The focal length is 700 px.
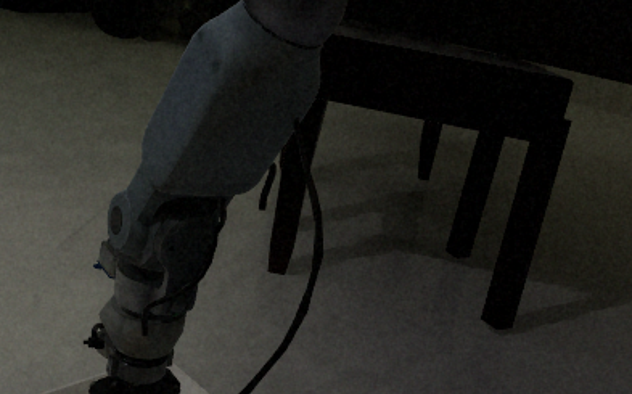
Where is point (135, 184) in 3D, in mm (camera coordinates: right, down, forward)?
(-160, -11, 612)

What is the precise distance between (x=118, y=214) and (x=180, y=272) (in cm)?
7.8

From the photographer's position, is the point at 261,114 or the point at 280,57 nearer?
the point at 280,57

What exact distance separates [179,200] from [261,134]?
4.68 inches

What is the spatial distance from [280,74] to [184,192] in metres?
0.139

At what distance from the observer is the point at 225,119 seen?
0.526m

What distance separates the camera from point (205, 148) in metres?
0.544

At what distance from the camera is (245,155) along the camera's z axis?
570 millimetres

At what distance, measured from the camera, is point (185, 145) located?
21.27 inches

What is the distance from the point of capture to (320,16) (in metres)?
0.484

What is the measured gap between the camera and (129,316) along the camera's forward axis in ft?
2.175

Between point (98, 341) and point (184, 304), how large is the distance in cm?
15.3

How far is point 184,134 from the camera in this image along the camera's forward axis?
0.539m

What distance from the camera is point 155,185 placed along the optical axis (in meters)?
0.579

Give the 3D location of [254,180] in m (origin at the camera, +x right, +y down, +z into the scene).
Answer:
(-0.054, -0.014, 0.608)

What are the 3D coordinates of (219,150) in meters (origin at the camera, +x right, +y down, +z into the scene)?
(-0.077, -0.037, 0.552)

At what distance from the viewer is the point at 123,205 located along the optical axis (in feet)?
2.051

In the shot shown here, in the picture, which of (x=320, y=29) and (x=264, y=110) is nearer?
(x=320, y=29)

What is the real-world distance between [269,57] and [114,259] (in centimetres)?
31.6

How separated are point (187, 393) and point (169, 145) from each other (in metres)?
0.479
